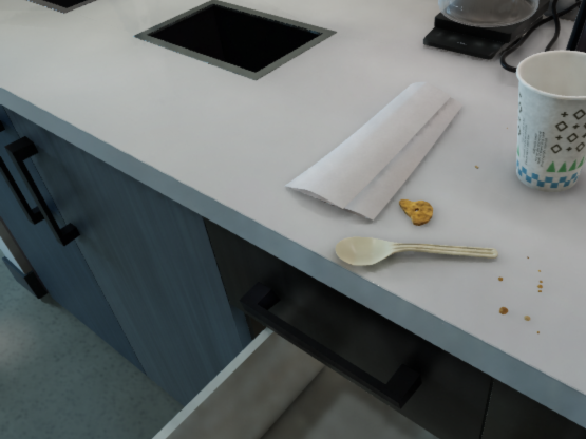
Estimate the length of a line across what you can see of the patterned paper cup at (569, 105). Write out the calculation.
True size ≈ 13.1 cm
Edges: (569, 50), (569, 187)
Apparent size = 187 − 50 = 137 px
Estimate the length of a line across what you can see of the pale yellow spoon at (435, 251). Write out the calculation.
True size ≈ 14.4 cm
Edges: (335, 251), (497, 251)
Apparent size = 497 − 335 = 162 px
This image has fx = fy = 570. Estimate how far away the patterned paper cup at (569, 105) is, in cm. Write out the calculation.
Depth = focal length × true size ÷ apparent size = 570 × 13.1 ÷ 137 = 54.5 cm
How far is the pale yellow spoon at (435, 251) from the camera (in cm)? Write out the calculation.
Depth = focal length × true size ÷ apparent size = 570 × 14.4 ÷ 162 = 50.7 cm
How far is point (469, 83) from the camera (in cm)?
72.9
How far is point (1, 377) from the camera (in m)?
1.474
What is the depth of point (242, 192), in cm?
59.6
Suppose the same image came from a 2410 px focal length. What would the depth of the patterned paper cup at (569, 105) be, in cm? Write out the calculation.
Depth = focal length × true size ÷ apparent size = 2410 × 13.1 ÷ 137 = 230.4 cm
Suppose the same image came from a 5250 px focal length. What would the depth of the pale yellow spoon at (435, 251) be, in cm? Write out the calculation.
Depth = focal length × true size ÷ apparent size = 5250 × 14.4 ÷ 162 = 466.7 cm
